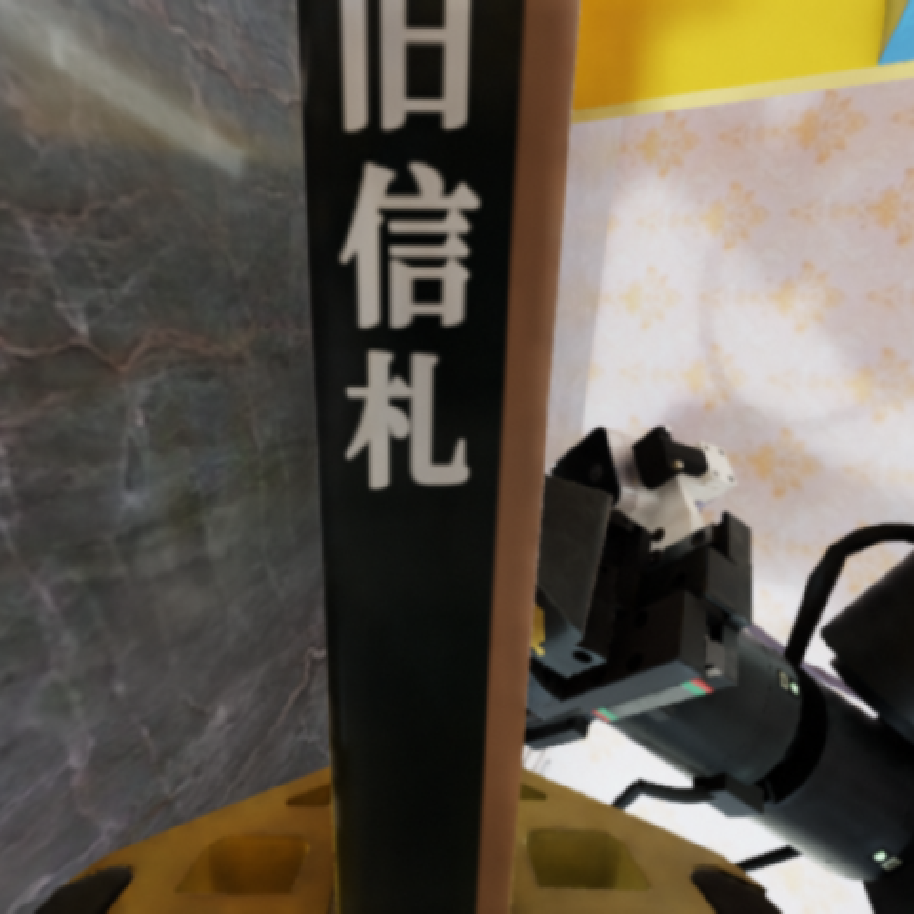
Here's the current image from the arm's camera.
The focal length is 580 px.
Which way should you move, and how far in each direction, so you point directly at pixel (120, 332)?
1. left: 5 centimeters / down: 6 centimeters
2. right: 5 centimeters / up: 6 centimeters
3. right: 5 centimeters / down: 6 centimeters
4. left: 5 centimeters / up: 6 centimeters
4
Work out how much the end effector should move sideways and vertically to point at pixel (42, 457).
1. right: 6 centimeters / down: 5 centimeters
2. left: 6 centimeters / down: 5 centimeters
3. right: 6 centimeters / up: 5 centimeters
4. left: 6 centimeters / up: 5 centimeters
4
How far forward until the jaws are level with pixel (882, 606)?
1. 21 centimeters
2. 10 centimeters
2
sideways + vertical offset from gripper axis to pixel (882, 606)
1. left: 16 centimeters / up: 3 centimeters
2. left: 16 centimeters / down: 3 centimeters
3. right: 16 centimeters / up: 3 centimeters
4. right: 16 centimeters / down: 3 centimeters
4
